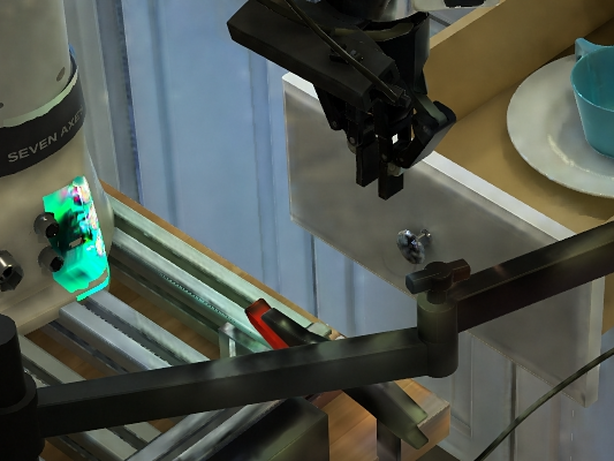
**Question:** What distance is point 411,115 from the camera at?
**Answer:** 1.69 m

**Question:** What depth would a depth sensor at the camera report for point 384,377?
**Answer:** 1.36 m

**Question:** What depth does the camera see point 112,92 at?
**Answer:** 2.75 m

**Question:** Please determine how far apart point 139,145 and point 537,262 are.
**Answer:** 1.48 m

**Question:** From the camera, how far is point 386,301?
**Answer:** 2.55 m

